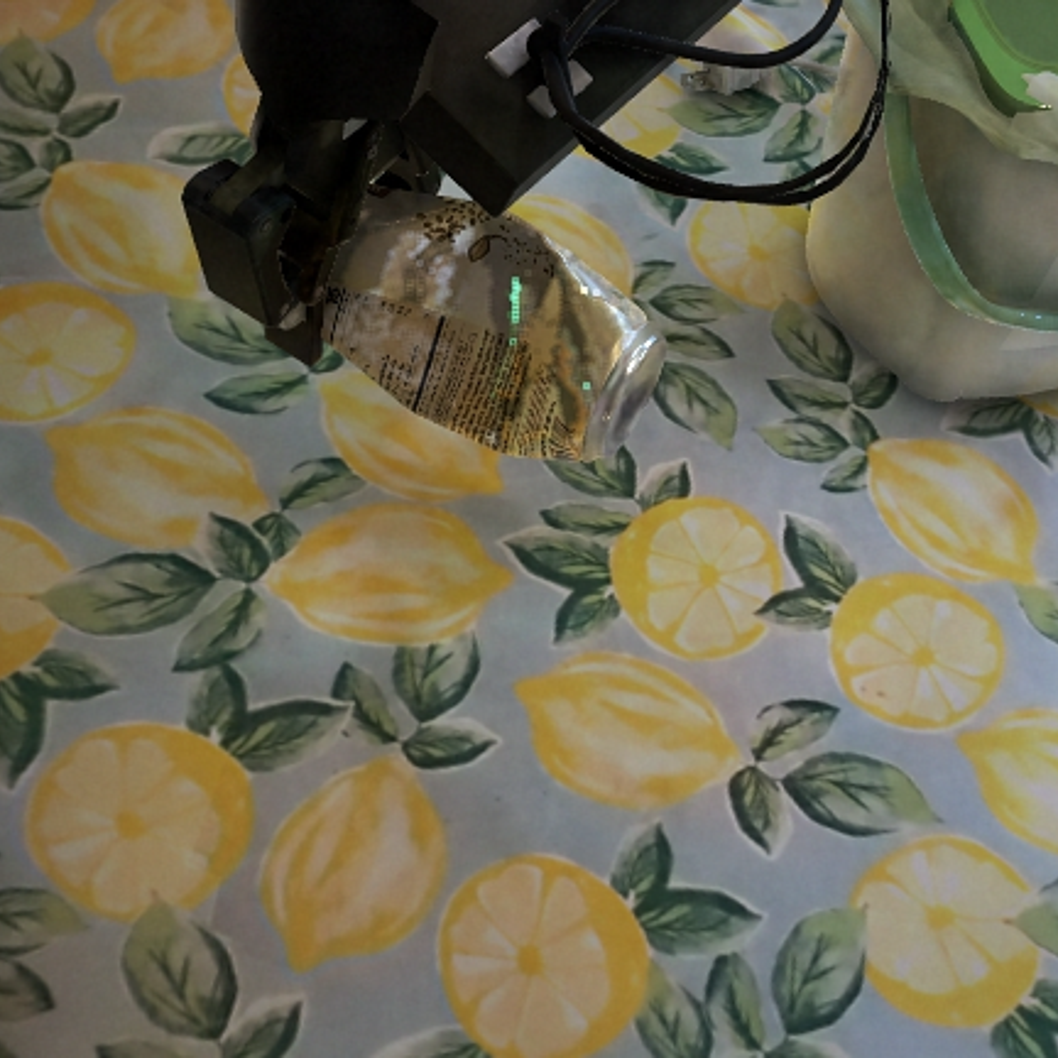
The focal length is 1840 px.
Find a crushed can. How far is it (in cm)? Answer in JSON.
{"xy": [459, 297], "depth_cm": 65.9}
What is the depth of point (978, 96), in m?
0.67
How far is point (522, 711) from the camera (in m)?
0.71
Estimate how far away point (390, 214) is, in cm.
65.4
